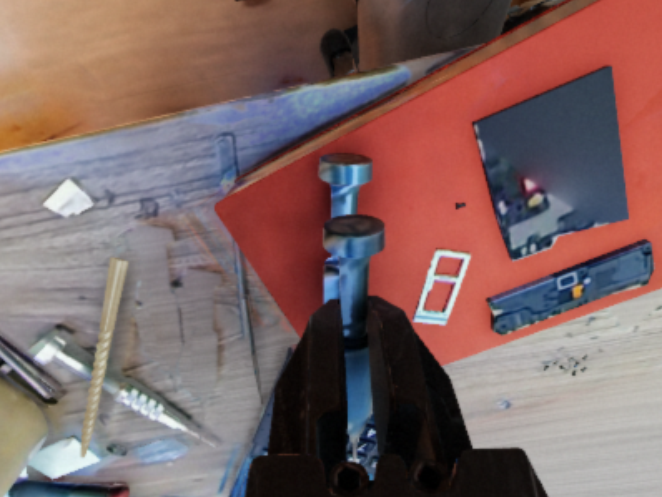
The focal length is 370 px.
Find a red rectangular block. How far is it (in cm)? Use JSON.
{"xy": [428, 168], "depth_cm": 13.1}
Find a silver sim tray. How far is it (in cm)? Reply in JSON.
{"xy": [436, 318], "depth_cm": 16.5}
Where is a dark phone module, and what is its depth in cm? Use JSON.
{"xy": [627, 275], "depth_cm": 15.3}
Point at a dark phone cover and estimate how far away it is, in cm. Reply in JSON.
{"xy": [574, 173], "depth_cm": 13.1}
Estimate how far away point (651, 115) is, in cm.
12.4
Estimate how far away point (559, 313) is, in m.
0.162
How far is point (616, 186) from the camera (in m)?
0.134
